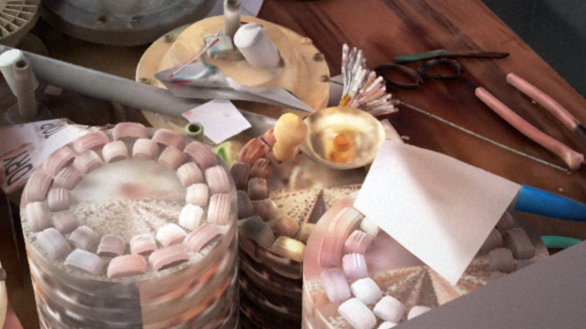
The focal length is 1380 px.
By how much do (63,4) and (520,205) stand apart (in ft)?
1.582

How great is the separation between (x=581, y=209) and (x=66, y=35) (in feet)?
1.789

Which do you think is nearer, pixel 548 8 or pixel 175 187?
pixel 175 187

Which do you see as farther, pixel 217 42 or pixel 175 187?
pixel 217 42

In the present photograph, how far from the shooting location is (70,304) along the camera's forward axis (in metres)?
0.810

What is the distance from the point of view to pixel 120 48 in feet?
4.506

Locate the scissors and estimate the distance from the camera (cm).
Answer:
(421, 57), 137.1 cm

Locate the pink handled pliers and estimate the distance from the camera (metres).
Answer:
[556,146], 1.271 metres

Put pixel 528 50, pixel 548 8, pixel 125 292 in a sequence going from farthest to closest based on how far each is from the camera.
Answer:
pixel 548 8 → pixel 528 50 → pixel 125 292

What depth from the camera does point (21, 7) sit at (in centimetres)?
128.7

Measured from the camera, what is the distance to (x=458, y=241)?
752mm

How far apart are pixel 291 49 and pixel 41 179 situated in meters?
0.473

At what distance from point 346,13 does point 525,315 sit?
85.5 cm

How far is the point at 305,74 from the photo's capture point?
4.189ft

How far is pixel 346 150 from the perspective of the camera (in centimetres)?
90.9

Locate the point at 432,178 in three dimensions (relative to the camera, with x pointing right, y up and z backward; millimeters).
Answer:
(80, -8, -788)

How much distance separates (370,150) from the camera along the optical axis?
906 mm

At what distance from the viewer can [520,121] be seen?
50.98 inches

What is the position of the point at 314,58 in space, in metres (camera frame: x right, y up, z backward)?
(0.020, 0.099, -1.300)
